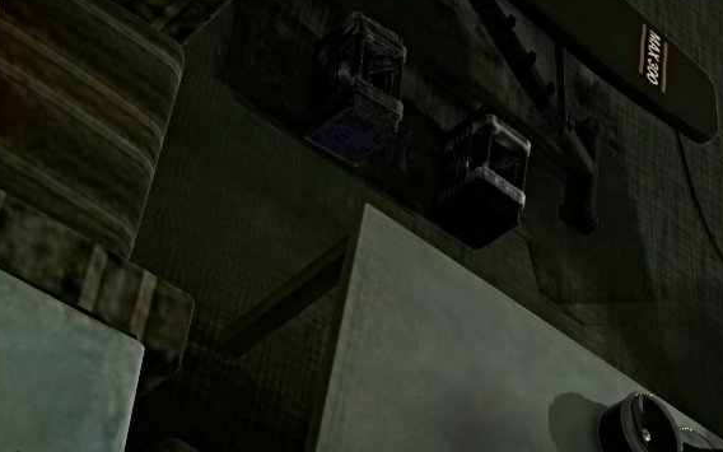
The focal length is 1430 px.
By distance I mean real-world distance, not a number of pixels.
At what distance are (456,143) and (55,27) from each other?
1351 mm

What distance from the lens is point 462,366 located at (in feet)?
7.75

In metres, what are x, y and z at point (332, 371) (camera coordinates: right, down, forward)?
(-0.041, 0.217, 2.168)

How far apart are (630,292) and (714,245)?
49.5 centimetres

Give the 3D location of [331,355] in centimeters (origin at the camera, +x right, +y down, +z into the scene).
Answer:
(-4.4, 19.6, 219.0)

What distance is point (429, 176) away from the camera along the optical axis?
3280 mm

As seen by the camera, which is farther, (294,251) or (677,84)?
(677,84)

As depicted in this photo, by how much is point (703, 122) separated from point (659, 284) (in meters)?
0.50

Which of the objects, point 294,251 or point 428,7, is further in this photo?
point 428,7

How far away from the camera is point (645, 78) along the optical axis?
3.32 m

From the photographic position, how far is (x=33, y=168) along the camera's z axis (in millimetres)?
1983

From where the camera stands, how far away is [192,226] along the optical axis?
2743mm

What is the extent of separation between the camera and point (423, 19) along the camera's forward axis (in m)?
3.56

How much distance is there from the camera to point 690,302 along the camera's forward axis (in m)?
3.76

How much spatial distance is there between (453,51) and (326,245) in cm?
84.2

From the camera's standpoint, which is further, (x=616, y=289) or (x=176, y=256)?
(x=616, y=289)

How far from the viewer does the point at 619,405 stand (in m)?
2.49
